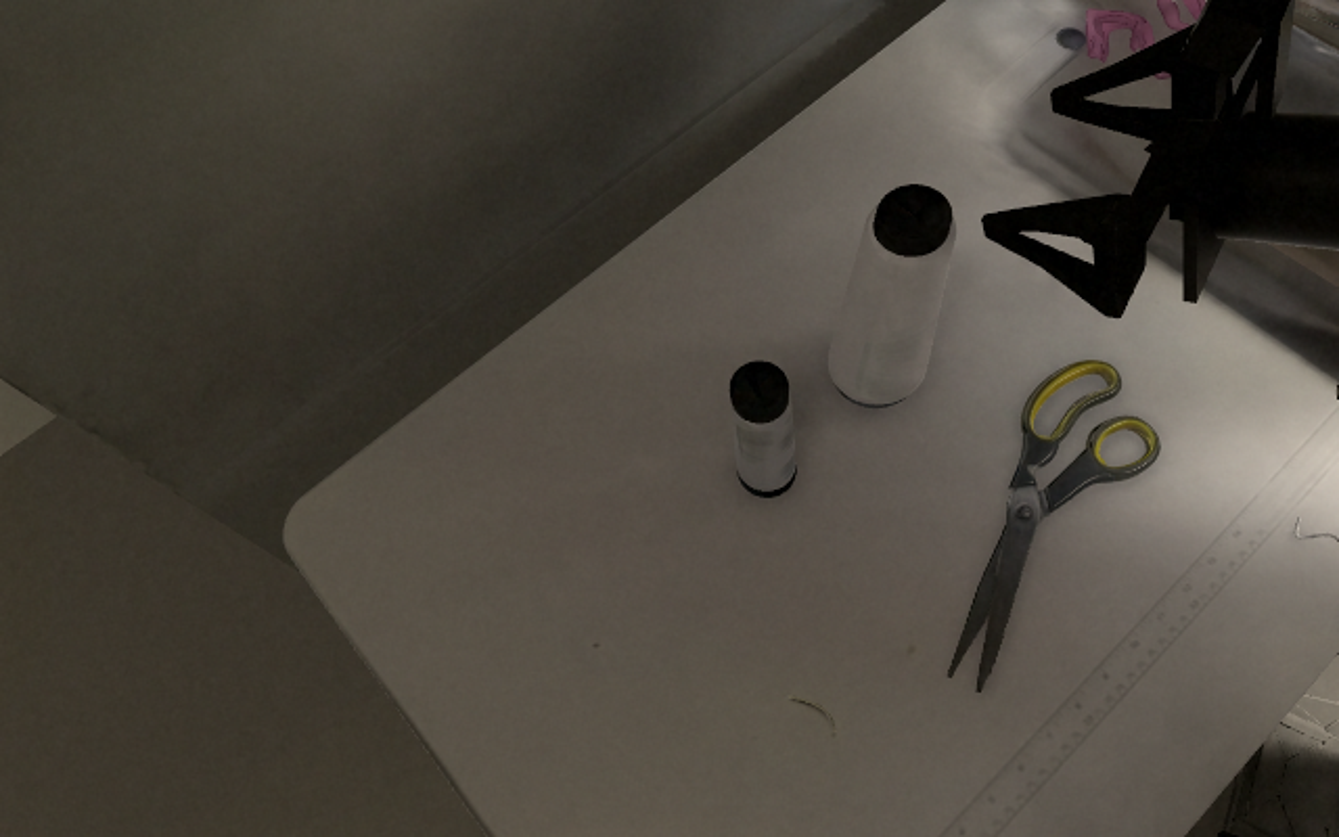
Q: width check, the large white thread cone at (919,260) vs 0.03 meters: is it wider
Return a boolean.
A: True
